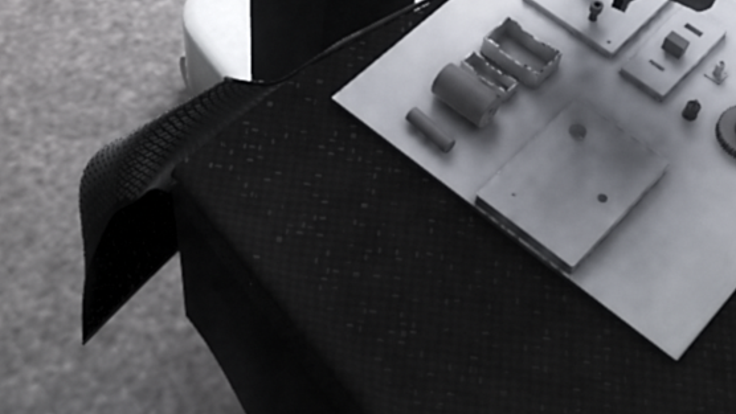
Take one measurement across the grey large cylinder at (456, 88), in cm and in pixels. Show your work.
Real span: about 6.5 cm
Edge pixels: (436, 74), (494, 114)
Apparent span = sqrt((494 - 436)^2 + (114 - 74)^2) = 70 px
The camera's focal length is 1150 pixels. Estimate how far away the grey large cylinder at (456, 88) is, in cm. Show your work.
Distance from the camera = focal length * real span / apparent span = 1150 * 6.5 / 70 = 106.8 cm
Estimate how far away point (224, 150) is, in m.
1.027
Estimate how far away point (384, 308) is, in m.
0.954
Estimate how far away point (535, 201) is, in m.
0.999
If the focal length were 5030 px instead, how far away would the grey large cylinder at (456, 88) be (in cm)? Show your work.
Distance from the camera = focal length * real span / apparent span = 5030 * 6.5 / 70 = 467.1 cm
